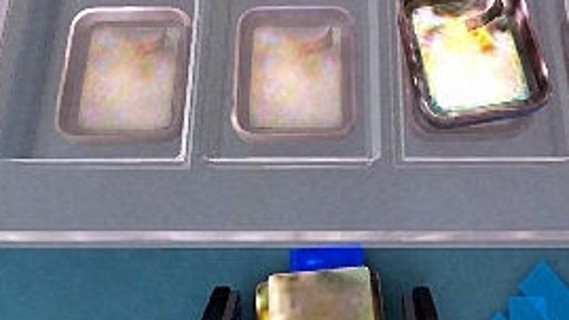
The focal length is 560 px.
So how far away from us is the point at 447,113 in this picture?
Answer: I'd say 6.4 inches.
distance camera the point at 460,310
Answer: The depth is 6.5 inches.
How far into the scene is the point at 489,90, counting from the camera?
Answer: It's about 6.4 inches away.
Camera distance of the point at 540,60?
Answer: The depth is 6.2 inches.
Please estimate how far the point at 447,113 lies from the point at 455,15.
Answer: roughly 1.3 inches
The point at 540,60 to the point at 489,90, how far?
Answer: That's roughly 0.7 inches.
